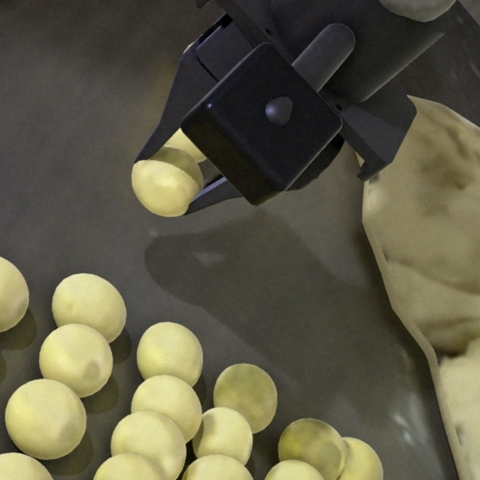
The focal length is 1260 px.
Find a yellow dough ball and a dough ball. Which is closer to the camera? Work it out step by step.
Yellow dough ball: at (173, 189), depth ≈ 55.7 cm
Dough ball: at (48, 416), depth ≈ 49.8 cm
Compare the depths: 49.8 < 55.7
Answer: dough ball
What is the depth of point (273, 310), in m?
0.664
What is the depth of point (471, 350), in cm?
70.8
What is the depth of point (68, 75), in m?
0.660
